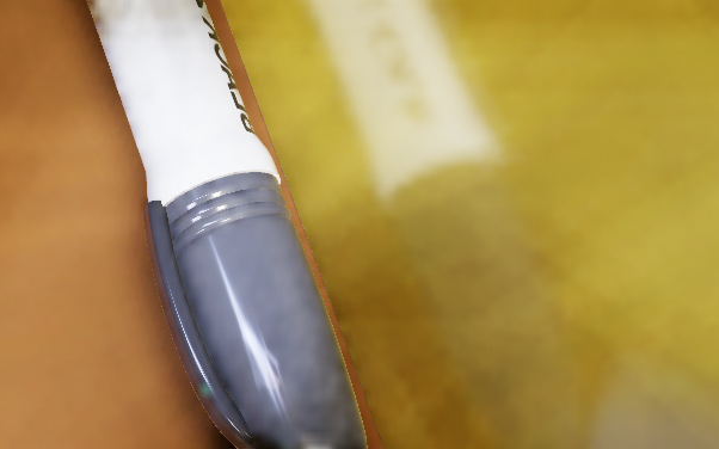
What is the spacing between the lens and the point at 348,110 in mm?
200

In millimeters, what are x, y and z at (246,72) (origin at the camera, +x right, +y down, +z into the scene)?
(-18, -24, 219)

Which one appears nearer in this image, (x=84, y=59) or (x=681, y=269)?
(x=681, y=269)

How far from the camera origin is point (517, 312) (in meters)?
0.177

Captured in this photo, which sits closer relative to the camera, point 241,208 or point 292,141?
point 241,208

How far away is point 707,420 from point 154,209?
7.7 centimetres

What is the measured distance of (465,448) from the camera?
18.7 centimetres

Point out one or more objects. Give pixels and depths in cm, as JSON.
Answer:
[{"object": "writing implement", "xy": [183, 88], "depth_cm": 18.8}]

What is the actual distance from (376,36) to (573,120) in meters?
0.038

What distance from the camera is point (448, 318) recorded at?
0.187 metres

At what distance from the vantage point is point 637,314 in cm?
16.2

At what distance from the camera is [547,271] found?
172 millimetres

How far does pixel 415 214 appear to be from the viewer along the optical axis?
19.1 cm

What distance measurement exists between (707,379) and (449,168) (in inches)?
1.84

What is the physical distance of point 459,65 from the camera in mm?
181

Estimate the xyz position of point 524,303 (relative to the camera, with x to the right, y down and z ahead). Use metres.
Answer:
(0.021, 0.010, 0.176)

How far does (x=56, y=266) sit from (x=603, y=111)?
75 millimetres
